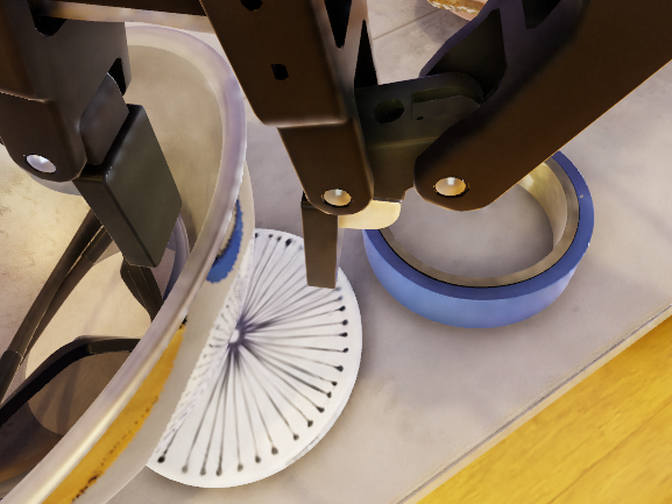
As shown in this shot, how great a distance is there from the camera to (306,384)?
18.0cm

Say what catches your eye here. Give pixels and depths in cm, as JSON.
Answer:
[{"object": "blue tape roll", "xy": [465, 311], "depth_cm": 17.9}]

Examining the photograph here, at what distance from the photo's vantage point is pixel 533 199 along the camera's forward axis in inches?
8.63

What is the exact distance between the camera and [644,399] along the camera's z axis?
874 mm

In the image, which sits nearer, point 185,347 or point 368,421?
point 185,347

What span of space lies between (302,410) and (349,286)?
2.02 inches

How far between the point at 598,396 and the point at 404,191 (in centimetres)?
96.6

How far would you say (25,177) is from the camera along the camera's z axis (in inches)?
8.70

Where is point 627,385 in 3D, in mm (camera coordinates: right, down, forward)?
(533, 240, 890)

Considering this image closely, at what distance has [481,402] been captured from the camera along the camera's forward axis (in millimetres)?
178

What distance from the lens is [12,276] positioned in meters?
0.221

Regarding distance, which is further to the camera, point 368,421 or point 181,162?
point 181,162

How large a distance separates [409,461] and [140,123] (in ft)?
0.459

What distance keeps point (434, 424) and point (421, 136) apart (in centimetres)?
13.2

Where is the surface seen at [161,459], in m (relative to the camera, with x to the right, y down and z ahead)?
(-0.061, 0.071, 0.174)

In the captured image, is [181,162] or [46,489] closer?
[46,489]

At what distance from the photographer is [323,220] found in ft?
0.299

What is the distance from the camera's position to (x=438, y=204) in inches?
3.05
